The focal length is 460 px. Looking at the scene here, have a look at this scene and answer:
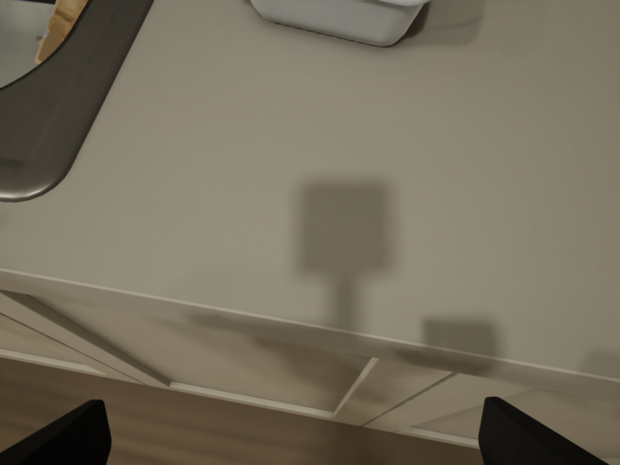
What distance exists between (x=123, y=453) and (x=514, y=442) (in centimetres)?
108.8

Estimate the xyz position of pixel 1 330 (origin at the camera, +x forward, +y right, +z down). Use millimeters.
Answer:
(681, -460, 146)

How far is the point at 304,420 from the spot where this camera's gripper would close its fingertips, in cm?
98.7

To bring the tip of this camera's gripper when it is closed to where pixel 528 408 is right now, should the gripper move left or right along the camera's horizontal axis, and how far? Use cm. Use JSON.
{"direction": "right", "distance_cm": 24.2}

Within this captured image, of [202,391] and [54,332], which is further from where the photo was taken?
[202,391]

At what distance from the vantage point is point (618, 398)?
22.2 centimetres

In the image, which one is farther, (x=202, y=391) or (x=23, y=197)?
(x=202, y=391)

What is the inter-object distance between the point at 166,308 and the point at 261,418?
2.909 feet

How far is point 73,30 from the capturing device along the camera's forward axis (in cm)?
28.6

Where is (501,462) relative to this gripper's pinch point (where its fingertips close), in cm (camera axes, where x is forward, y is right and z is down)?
(-1.0, 4.5, 0.5)

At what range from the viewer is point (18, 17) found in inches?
18.93

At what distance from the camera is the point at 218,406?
1.032 metres

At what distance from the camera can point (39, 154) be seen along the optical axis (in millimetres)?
240

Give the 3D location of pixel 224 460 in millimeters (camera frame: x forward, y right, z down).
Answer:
(984, -184, 491)

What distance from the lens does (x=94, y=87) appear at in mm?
262

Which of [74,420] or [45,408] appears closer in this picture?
[74,420]

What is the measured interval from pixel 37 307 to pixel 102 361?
293mm

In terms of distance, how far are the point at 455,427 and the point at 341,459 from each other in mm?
332

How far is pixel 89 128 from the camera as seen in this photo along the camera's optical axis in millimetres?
252

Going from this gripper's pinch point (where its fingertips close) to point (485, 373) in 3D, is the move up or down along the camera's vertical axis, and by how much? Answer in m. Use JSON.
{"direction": "down", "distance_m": 0.025}

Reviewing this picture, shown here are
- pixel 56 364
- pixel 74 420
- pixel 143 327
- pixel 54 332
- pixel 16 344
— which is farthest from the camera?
pixel 56 364

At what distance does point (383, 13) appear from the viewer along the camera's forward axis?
253mm

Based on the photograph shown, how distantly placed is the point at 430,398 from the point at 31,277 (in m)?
0.396

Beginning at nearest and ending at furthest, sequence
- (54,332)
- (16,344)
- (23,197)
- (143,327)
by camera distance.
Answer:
(23,197) → (143,327) → (54,332) → (16,344)

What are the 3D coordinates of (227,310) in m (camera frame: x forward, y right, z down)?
(0.209, -0.037, 0.036)

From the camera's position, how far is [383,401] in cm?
55.4

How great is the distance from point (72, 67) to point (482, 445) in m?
0.287
